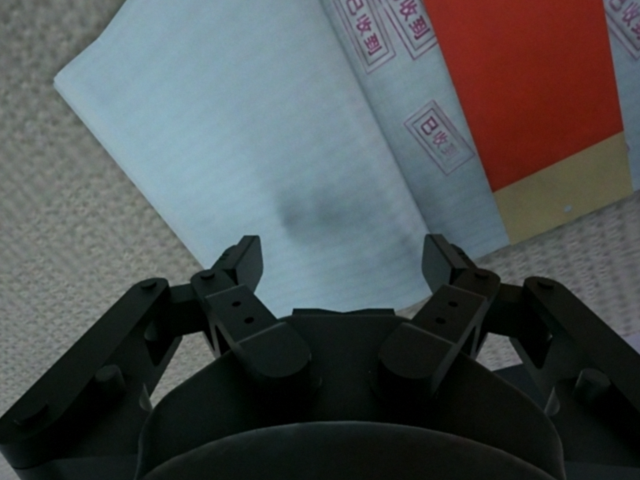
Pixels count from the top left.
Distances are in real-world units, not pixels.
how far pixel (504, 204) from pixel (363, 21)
As the crow flies, pixel (504, 204) to pixel (363, 21) is 124 millimetres.
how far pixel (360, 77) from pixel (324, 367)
As the crow flies, pixel (360, 77) to pixel (324, 367) is 141 millimetres.
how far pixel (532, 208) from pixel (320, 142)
As the crow flies, pixel (532, 208) to pixel (320, 142) is 131 millimetres.
